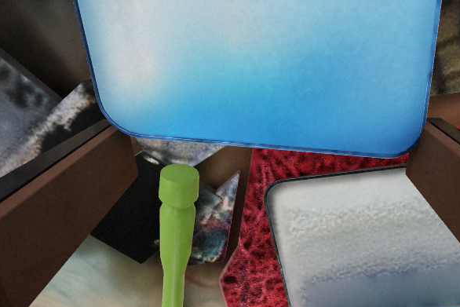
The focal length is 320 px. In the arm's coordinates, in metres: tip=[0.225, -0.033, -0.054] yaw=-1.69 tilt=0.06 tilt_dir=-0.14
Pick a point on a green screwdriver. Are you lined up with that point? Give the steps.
Green screwdriver: at (174, 264)
Going straight down, the gripper lands at: (272, 114)
Offset right in the picture ≈ -0.038 m
Offset up in the picture ≈ -0.054 m
Picture right, in the arm's axes = (cos(yaw), sin(yaw)) = (cos(-1.69), sin(-1.69)) = (-0.119, -0.993)
Picture up, in the arm's axes = (-sin(yaw), cos(yaw)) = (0.993, -0.119)
Move = offset right · picture right + offset up · picture up = -0.038 · (-0.119, -0.993) + (-0.054) · (0.993, -0.119) = (-0.049, 0.044) m
Goal = tip + move = (0.225, -0.033) + (-0.049, 0.044) = (0.176, 0.011) m
Length of the move = √((-0.049)² + 0.044²) = 0.066 m
Lined up (within 0.02 m)? 0.066 ≥ 0.02, so no
